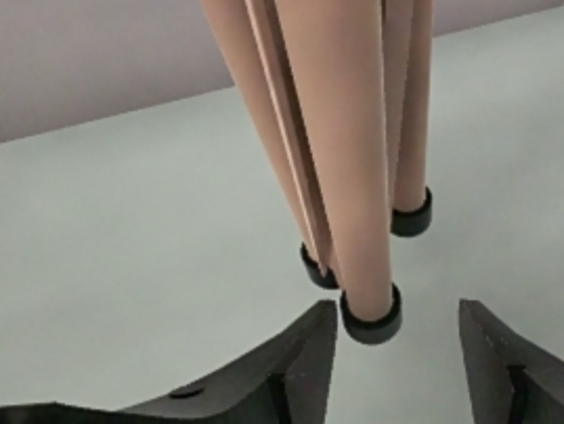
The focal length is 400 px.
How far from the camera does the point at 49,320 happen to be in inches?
11.66

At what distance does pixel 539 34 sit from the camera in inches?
13.20

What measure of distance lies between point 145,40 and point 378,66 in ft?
1.412

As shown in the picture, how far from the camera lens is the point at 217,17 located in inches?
3.06

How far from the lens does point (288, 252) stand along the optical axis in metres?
0.270

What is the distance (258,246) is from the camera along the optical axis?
28.1 cm

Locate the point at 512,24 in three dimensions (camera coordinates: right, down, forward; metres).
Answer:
(0.235, -0.185, 0.356)

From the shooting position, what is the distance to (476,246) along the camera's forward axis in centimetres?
22.6

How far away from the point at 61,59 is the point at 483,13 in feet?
1.402

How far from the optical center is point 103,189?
362 mm

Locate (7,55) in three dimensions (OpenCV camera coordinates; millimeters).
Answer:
(-213, -131, 456)

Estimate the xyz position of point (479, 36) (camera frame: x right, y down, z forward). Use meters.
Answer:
(0.199, -0.168, 0.357)

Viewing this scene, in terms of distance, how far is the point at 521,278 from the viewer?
0.667ft

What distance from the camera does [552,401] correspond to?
54 mm
